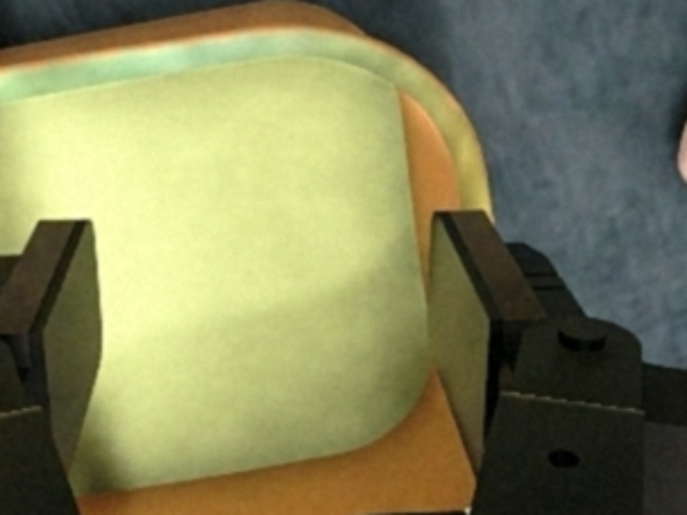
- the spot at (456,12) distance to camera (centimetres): 24
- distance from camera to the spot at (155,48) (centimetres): 19
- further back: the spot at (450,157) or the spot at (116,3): spot at (116,3)
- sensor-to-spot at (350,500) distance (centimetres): 26
